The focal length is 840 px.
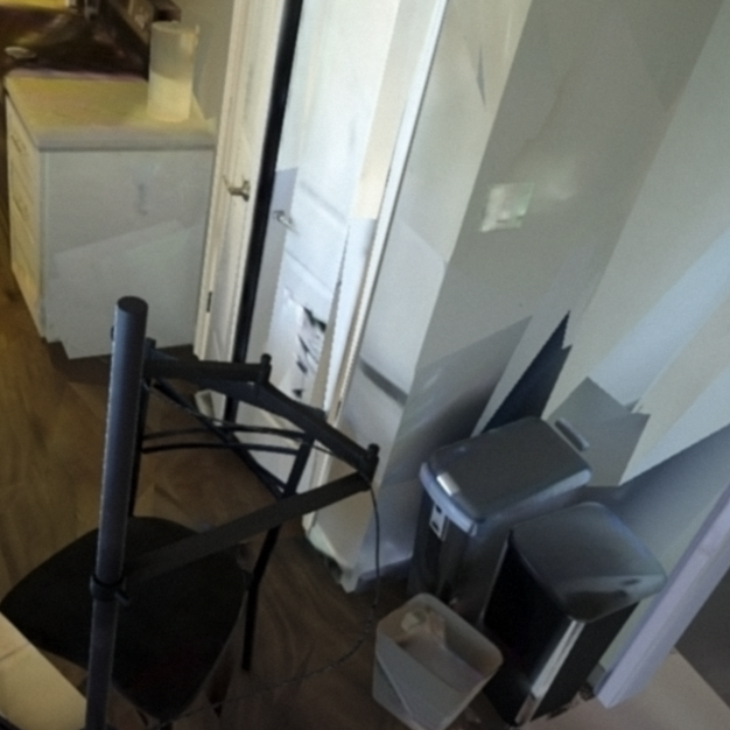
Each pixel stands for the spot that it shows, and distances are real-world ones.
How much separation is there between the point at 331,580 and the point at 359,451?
4.662 ft

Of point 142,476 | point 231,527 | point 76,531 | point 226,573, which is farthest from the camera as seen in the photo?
point 142,476

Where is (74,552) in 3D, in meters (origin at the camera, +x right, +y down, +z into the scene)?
(-0.662, 0.426, 1.890)

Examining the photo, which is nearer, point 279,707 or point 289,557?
point 279,707

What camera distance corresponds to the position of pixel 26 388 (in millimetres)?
2984

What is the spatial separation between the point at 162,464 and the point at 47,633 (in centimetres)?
114.1

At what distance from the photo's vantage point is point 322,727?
7.174ft

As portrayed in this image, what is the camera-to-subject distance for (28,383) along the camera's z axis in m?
3.01

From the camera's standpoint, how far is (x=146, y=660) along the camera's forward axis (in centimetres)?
170.4

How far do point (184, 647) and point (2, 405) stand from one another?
4.974ft

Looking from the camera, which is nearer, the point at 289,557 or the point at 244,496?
the point at 289,557

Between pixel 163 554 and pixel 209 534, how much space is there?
0.07m

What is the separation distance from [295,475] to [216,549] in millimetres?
733

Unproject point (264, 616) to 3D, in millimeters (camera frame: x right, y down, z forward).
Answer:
(-294, 731, 2424)

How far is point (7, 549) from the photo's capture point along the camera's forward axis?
242.0cm

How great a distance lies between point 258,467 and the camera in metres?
1.94

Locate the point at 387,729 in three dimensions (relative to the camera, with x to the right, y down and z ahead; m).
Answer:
(0.060, 0.970, 2.221)

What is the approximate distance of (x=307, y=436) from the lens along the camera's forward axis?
182.7 centimetres

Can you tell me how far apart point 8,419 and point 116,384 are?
7.259 feet

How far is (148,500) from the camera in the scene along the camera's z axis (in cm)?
268.4

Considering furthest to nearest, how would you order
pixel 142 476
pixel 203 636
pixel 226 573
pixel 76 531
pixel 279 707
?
pixel 142 476 → pixel 76 531 → pixel 279 707 → pixel 226 573 → pixel 203 636

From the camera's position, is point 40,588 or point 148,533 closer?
point 40,588

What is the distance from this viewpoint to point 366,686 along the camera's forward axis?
2312 mm
